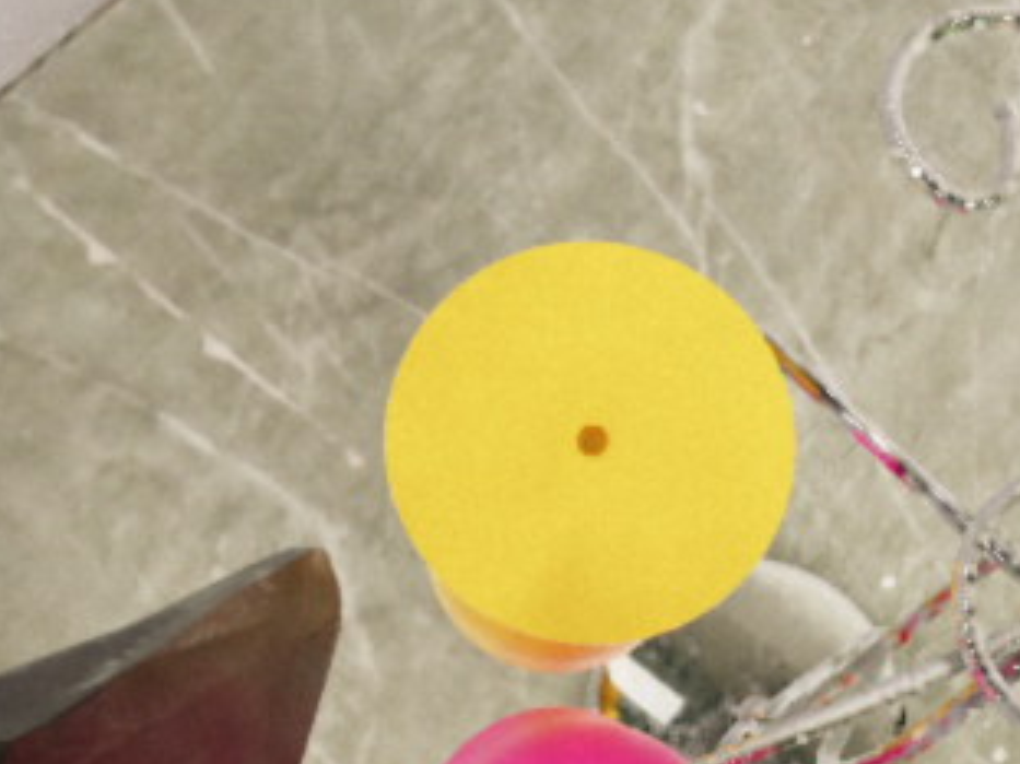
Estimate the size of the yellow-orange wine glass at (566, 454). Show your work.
Actual size ≈ 7.5 cm
Opposite edges: (406, 535), (770, 353)
Size in pixels = √((770 − 406)² + (535 − 353)²) = 407 px
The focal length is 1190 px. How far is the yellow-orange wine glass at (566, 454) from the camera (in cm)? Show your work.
Distance = focal length × actual size / size in pixels = 1190 × 7.5 / 407 = 21.9 cm
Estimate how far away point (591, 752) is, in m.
0.29
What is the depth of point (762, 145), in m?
0.63
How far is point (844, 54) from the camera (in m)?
0.66
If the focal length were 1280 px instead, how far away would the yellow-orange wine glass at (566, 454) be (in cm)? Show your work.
Distance = focal length × actual size / size in pixels = 1280 × 7.5 / 407 = 23.6 cm
